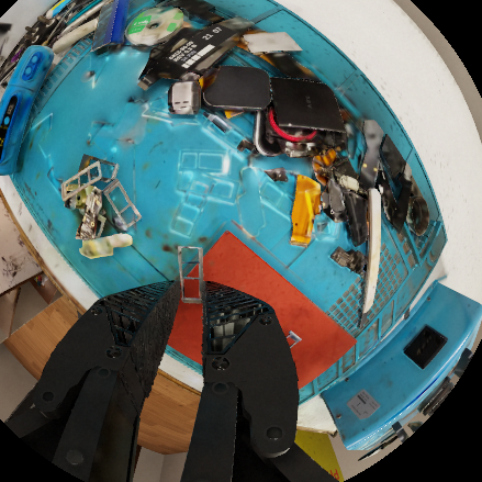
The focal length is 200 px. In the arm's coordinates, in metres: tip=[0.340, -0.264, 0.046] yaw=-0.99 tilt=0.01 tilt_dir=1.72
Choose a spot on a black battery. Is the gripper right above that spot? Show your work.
Black battery: at (305, 104)
Going straight down, the gripper lands at: (194, 277)
Offset right in the image ≈ 0.073 m
Offset up in the image ≈ 0.116 m
Image right, in the arm's axes = (cos(yaw), sin(yaw)) = (cos(-0.99), sin(-0.99)) = (0.549, -0.836)
Image up, in the arm's axes = (-sin(yaw), cos(yaw)) = (0.836, 0.549)
Move = offset right × image right + offset up × image up = 0.073 × (0.549, -0.836) + 0.116 × (0.836, 0.549) = (0.137, 0.003) m
New position = tip + move = (0.340, -0.264) + (0.137, 0.003) = (0.477, -0.261) m
Distance to move = √(0.137² + 0.003²) = 0.137 m
Lined up (within 0.02 m)? 0.137 ≥ 0.02, so no
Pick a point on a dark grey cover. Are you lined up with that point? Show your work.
Dark grey cover: at (235, 90)
Going straight down, the gripper lands at: (194, 277)
Offset right in the image ≈ 0.027 m
Offset up in the image ≈ 0.123 m
Image right, in the arm's axes = (cos(yaw), sin(yaw)) = (cos(-0.99), sin(-0.99)) = (0.549, -0.836)
Image up, in the arm's axes = (-sin(yaw), cos(yaw)) = (0.836, 0.549)
Move = offset right × image right + offset up × image up = 0.027 × (0.549, -0.836) + 0.123 × (0.836, 0.549) = (0.118, 0.045) m
New position = tip + move = (0.340, -0.264) + (0.118, 0.045) = (0.458, -0.219) m
Distance to move = √(0.118² + 0.045²) = 0.126 m
Lined up (within 0.02 m)? 0.126 ≥ 0.02, so no
